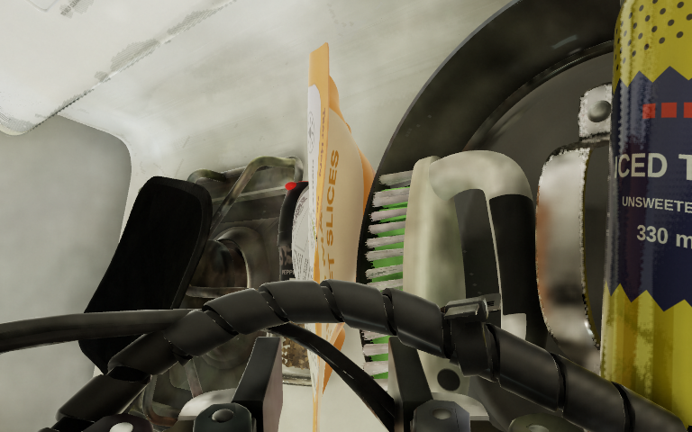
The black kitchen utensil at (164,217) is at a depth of 20 in.
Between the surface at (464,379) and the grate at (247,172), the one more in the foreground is the surface at (464,379).
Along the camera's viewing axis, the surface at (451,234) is 10 in out.
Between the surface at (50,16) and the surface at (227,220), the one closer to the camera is the surface at (50,16).
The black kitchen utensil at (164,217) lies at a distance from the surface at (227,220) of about 3 in.
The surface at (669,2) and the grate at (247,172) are 13 in apart.
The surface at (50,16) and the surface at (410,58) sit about 9 in from each other.
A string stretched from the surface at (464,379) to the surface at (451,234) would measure 2 in.
